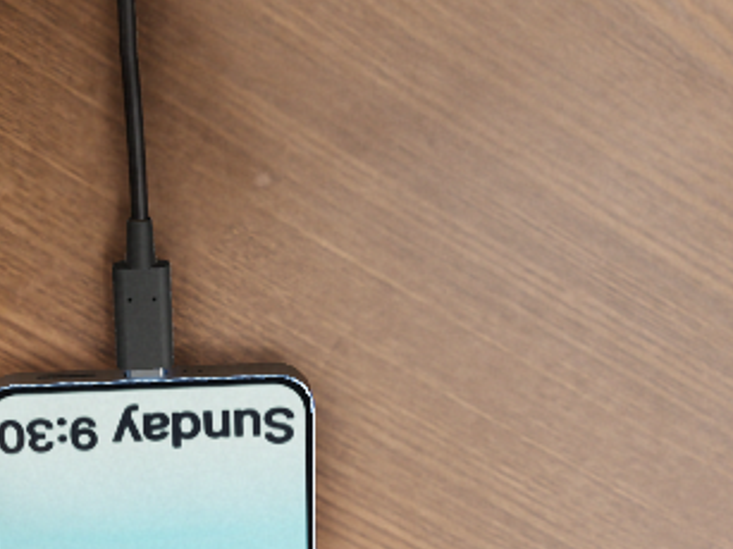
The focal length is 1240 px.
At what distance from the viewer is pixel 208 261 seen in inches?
10.17

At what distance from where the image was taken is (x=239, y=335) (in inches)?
10.41

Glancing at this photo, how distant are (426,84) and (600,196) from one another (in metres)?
0.04

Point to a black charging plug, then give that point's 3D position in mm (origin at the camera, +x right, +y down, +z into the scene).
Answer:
[132, 321], at (-48, 10, 252)

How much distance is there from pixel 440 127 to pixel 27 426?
0.11 metres

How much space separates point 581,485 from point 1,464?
128 mm

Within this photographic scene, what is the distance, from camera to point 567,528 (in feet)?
0.95

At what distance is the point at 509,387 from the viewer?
27.7cm

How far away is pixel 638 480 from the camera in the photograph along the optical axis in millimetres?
289

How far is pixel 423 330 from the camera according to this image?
270 millimetres

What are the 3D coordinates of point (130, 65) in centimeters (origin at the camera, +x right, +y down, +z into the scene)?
(-4.6, -4.1, 23.8)

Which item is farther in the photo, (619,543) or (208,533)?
(619,543)

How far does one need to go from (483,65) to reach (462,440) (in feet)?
0.27

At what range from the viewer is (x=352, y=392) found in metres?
0.27

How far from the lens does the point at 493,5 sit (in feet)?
0.82

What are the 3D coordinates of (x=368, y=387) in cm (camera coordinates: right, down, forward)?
(0.0, 2.4, 27.2)
